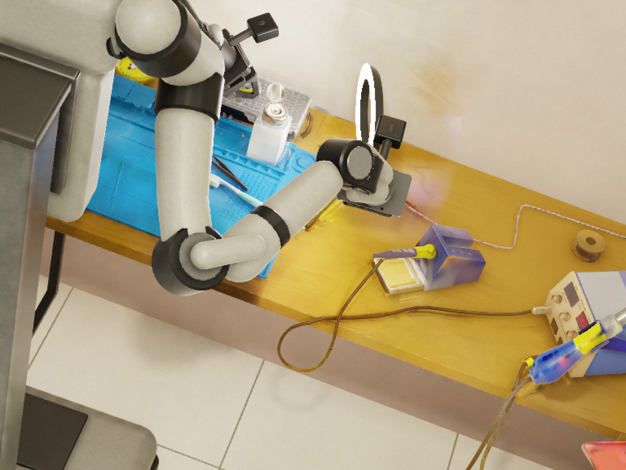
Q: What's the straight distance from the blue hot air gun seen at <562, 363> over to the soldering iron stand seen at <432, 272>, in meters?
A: 0.28 metres
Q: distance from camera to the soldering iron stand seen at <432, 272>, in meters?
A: 2.56 metres
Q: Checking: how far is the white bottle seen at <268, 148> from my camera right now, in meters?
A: 2.66 metres
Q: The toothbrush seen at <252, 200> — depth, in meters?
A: 2.61 metres
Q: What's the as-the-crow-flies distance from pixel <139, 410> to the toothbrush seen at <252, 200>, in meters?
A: 0.76 metres
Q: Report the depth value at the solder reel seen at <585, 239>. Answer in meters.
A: 2.69 metres
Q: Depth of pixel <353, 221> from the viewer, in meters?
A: 2.65 metres
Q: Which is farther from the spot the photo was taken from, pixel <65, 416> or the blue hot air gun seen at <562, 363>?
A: Pixel <65, 416>
